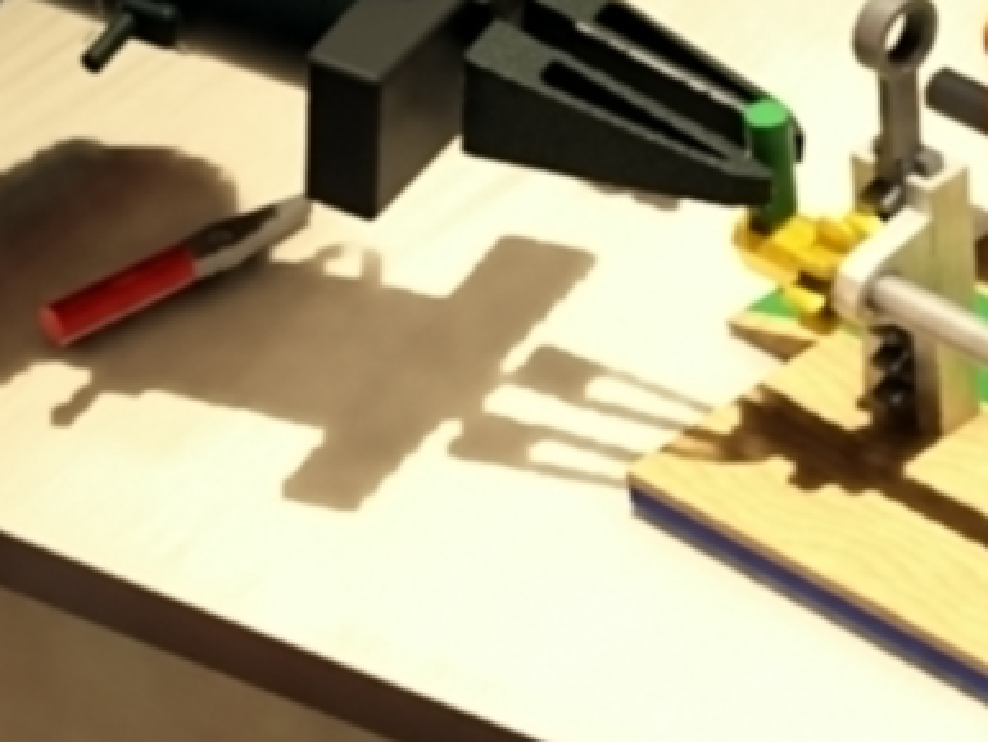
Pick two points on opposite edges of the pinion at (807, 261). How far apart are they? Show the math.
Physical size ≈ 2.7 cm
Edges: (806, 216), (809, 331)
Size in pixels = √((809 − 806)² + (331 − 216)²) = 115 px
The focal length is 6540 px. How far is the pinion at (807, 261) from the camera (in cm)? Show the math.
Depth = focal length × physical size ÷ size in pixels = 6540 × 2.7 ÷ 115 = 153.5 cm
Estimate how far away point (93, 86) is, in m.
1.743
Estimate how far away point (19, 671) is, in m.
1.616
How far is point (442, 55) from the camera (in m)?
1.534
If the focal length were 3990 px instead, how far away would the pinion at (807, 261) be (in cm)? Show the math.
Depth = focal length × physical size ÷ size in pixels = 3990 × 2.7 ÷ 115 = 93.7 cm
